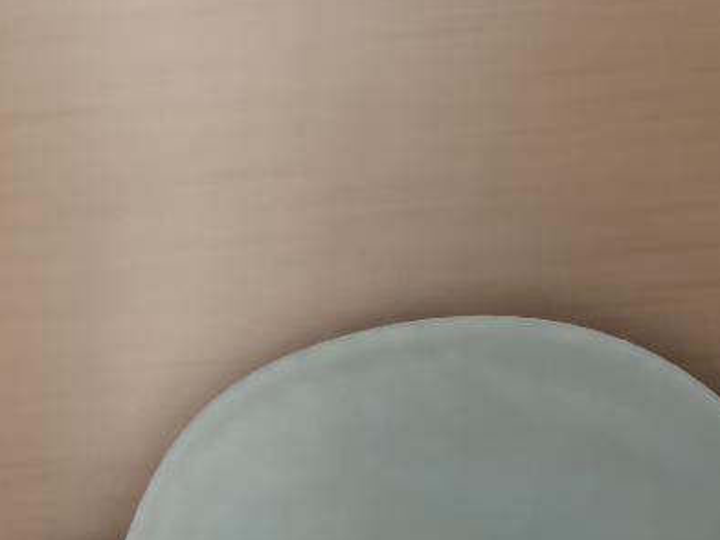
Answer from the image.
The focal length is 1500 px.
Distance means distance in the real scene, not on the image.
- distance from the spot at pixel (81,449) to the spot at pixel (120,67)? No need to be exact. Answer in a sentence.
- From the spot at pixel (81,449) to the spot at pixel (120,67) it is 0.04 metres.
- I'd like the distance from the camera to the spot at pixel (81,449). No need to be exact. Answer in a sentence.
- The spot at pixel (81,449) sits 0.16 metres from the camera.
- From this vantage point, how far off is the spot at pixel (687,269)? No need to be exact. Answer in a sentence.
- The scene depth at the spot at pixel (687,269) is 0.15 metres.
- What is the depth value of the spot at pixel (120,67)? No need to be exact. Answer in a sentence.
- From where the picture was taken, the spot at pixel (120,67) is about 0.15 metres away.
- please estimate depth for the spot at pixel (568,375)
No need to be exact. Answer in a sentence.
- Along the camera's viewing axis, the spot at pixel (568,375) is 0.14 metres out.
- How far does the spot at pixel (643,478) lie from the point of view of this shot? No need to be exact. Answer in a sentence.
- Measured from the camera, the spot at pixel (643,478) is 0.14 metres away.
